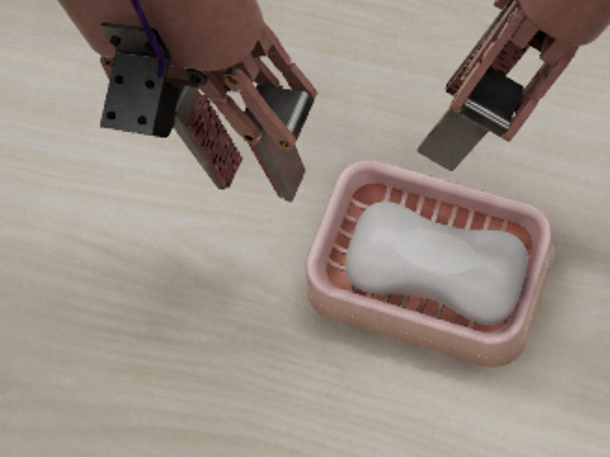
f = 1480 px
In this image, the depth of the spot at (372, 259) is roughly 764 millimeters.
The depth of the spot at (471, 316) is 758 millimeters.
The spot at (203, 132) sits 729 millimeters from the camera.
From where the picture was taken, the spot at (166, 333) is about 810 millimeters away.
Between the spot at (203, 132) and the spot at (0, 262), the distance is 176 millimeters.
The direct distance between the spot at (372, 259) and the spot at (471, 316) works out to 58 millimeters.
The spot at (0, 262) appears at a camera distance of 836 millimeters.
The z-distance from the camera to the spot at (441, 294) is 760 millimeters.
